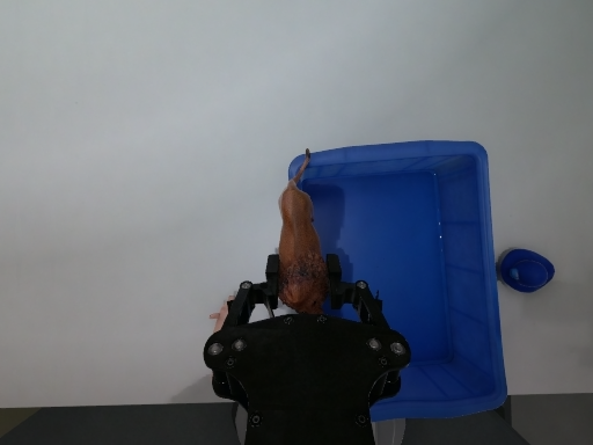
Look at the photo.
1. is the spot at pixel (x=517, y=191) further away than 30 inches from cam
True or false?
False
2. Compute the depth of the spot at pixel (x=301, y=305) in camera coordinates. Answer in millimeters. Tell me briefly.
The spot at pixel (x=301, y=305) is at a depth of 152 millimeters.
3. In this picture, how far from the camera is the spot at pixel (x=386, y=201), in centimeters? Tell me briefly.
Looking through the camera, the spot at pixel (x=386, y=201) is about 31.0 centimeters away.
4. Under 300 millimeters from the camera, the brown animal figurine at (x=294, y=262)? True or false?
True
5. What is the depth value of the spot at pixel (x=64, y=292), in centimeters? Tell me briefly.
The depth of the spot at pixel (x=64, y=292) is 31.5 centimeters.
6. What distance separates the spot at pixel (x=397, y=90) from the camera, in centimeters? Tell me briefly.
Relative to the camera, the spot at pixel (x=397, y=90) sits at a depth of 31.6 centimeters.
